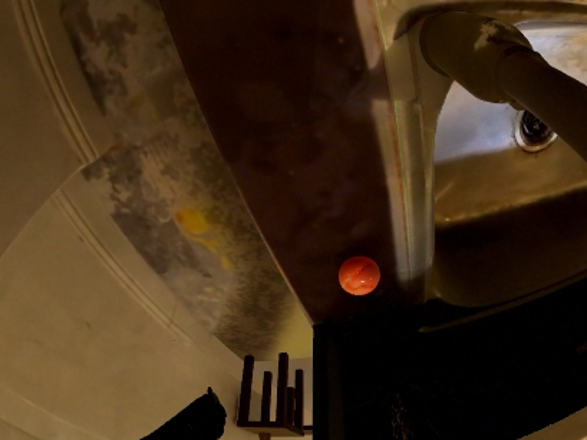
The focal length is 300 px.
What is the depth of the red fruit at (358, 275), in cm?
29.2
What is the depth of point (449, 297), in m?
0.375
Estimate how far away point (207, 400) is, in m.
0.076
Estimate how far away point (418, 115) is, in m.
0.204
